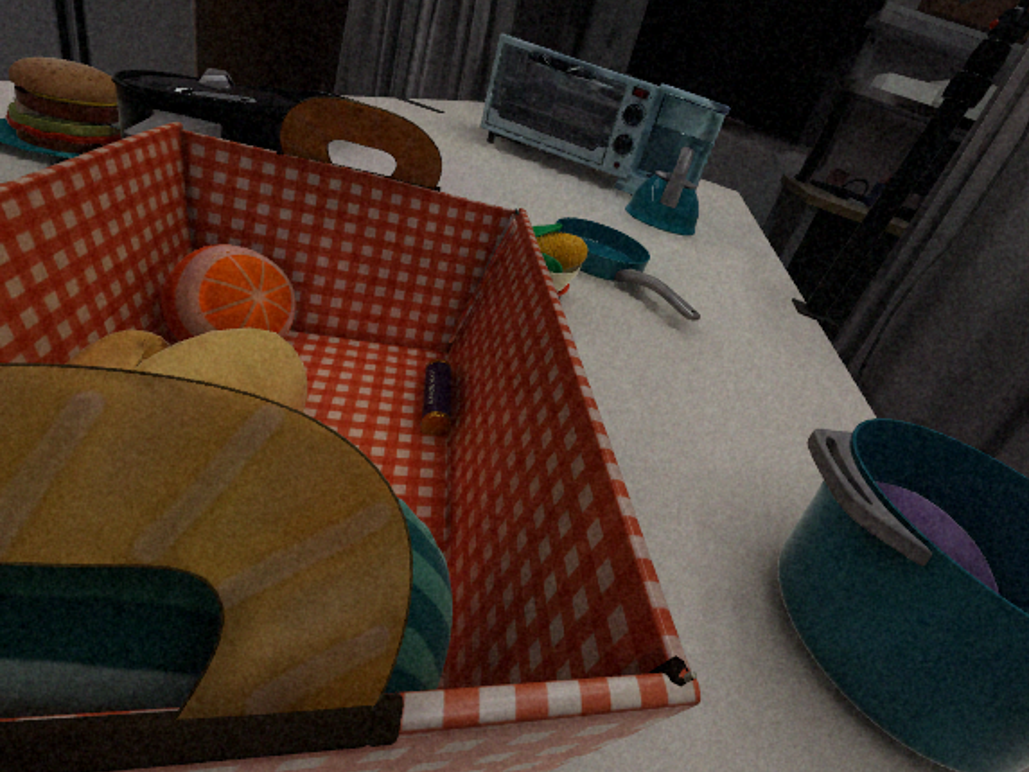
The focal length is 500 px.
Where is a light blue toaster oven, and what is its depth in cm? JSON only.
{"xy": [606, 130], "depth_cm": 95.5}
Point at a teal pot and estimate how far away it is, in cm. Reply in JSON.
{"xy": [888, 593], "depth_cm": 17.8}
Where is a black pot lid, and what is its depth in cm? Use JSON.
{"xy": [209, 94], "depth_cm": 35.2}
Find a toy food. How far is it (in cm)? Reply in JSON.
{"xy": [79, 78], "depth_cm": 38.8}
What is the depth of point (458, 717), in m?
0.071
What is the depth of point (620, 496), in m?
0.116
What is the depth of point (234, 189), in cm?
25.9
